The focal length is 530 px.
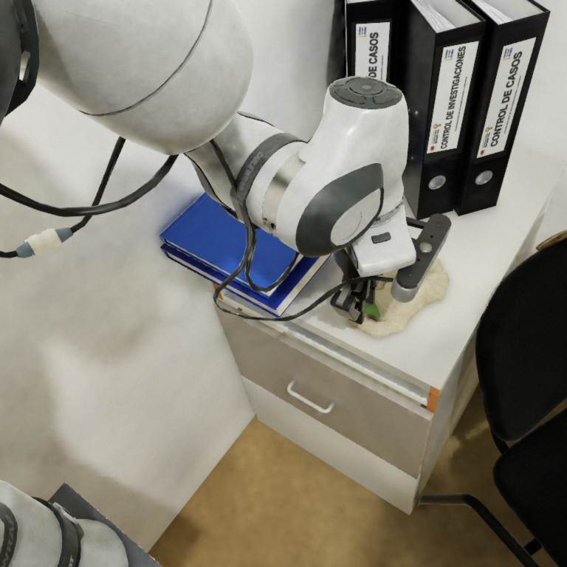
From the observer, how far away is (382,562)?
1255 mm

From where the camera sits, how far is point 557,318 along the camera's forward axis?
2.886 ft

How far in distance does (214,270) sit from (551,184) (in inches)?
25.20

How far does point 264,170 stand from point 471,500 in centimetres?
77.7

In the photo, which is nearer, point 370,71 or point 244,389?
point 370,71

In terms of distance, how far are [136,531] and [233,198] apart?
102.9cm

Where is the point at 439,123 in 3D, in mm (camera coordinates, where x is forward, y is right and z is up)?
(804, 237, 243)

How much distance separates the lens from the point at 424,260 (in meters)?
0.599

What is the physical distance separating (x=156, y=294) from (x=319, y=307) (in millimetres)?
295

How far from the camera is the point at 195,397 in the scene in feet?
3.956

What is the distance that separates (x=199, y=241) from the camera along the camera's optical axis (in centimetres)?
84.9

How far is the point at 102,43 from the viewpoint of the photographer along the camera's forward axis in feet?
0.782

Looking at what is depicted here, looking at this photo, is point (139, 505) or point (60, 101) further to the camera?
point (139, 505)

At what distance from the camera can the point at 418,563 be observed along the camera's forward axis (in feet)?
4.085

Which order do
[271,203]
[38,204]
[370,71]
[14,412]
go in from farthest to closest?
[370,71], [14,412], [271,203], [38,204]

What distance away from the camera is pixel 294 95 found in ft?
3.395

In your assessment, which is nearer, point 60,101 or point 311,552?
point 60,101

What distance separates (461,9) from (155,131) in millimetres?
621

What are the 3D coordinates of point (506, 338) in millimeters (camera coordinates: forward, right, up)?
(810, 341, -84)

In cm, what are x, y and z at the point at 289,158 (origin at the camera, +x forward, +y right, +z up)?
(48.9, 0.5, 11.6)

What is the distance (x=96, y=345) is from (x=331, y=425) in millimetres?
556

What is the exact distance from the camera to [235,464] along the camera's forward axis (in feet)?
4.747

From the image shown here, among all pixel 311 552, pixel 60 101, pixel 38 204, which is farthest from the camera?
pixel 311 552
